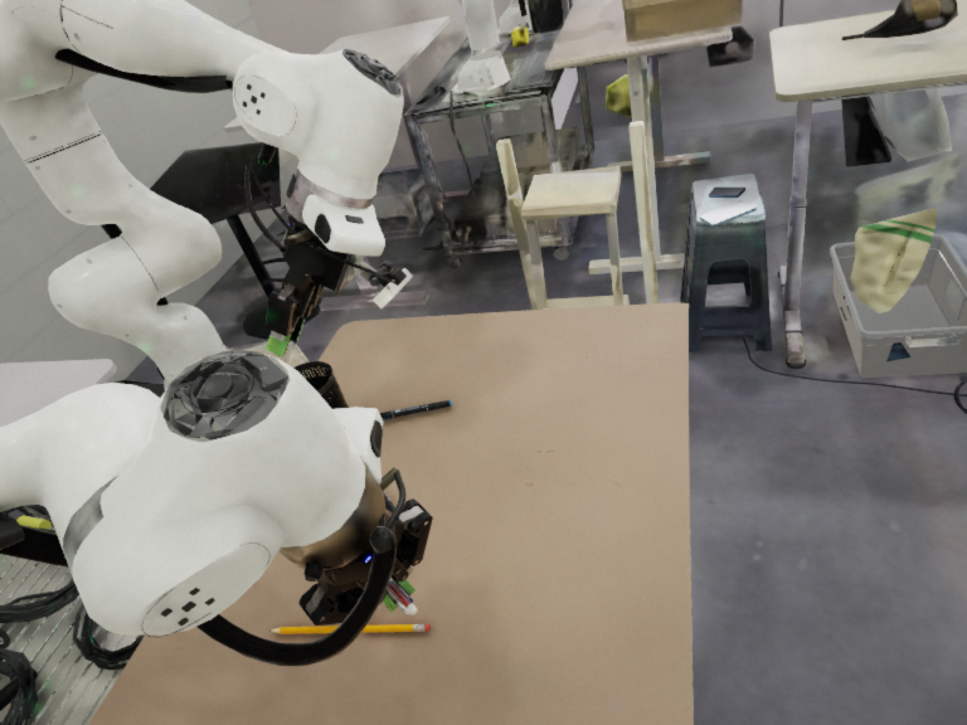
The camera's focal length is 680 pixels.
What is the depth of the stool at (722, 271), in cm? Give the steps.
Physical size ≈ 52.3 cm
Opposite edges: (718, 177), (726, 335)
Size in the image = √((726 − 718)² + (335 − 177)²) = 158 px
Depth = focal length × physical size ÷ size in the image = 680 × 52.3 ÷ 158 = 225.1 cm
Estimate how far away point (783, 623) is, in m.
1.540
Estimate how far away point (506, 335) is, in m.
1.086
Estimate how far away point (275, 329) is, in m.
0.793
